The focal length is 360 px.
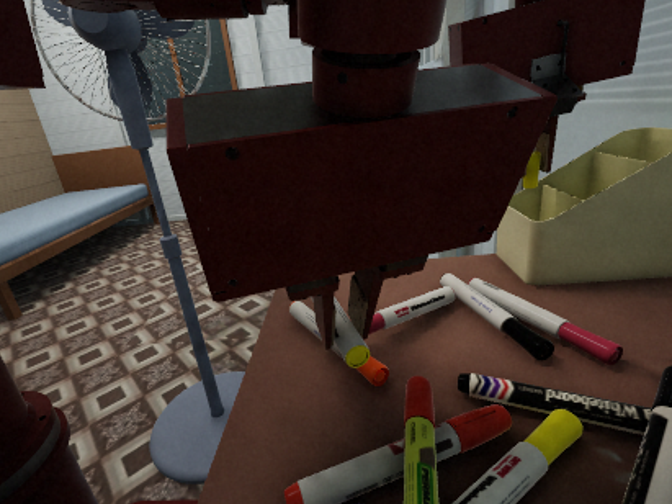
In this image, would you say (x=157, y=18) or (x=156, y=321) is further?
(x=156, y=321)

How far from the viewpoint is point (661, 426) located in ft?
0.615

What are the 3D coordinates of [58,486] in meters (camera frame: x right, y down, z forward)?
(-0.262, 0.220, 0.321)

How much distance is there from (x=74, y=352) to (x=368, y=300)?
79.64 inches

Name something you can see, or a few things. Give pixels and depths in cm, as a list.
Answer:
- grey pedestal stand [197, 416]: 120.5 cm
- white marker [353, 347]: 21.2 cm
- cream organiser tray [602, 229]: 35.2 cm

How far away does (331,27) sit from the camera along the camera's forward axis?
4.02 inches

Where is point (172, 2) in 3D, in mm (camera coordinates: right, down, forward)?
(-224, -341, 472)

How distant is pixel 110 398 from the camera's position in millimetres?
1369

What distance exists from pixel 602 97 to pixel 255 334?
1.513 metres

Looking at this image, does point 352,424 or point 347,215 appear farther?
point 352,424

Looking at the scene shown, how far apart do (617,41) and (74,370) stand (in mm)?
2013

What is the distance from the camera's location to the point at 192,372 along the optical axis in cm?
147.8

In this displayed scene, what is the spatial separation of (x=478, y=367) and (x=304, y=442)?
139mm

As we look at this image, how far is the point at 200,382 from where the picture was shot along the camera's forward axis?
137.6 centimetres

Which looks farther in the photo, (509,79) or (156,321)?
(156,321)

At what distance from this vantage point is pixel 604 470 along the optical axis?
19.9 cm

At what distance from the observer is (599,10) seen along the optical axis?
309 millimetres

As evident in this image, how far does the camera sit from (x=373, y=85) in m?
0.115
